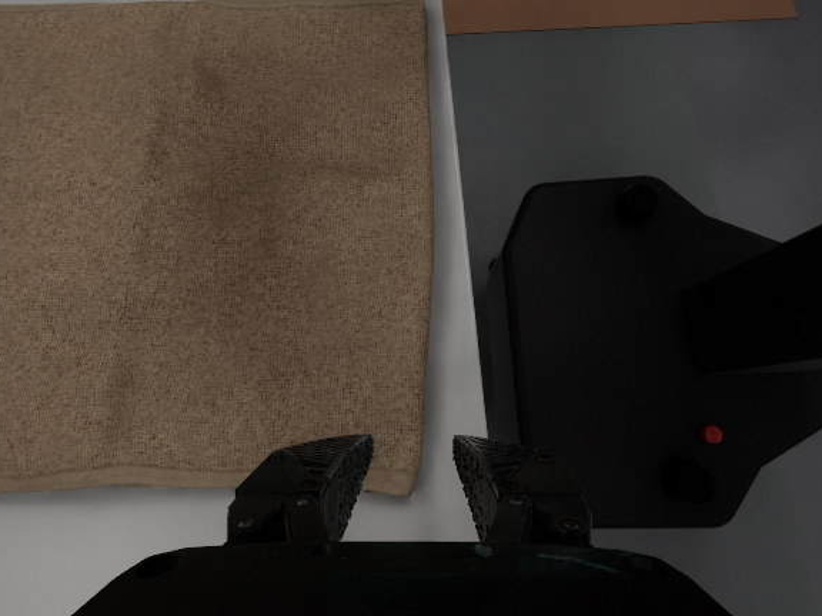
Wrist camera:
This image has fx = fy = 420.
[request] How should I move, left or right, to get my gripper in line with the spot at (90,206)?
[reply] left
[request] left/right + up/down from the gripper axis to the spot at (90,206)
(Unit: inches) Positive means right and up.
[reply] (-7.6, +4.9)
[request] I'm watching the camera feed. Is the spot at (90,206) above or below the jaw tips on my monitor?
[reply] above
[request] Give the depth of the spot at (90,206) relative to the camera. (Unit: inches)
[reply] 9.7
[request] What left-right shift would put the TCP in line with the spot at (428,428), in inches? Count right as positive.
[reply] +0.3
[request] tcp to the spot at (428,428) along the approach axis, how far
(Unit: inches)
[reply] 1.6
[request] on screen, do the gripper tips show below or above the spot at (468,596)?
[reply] above
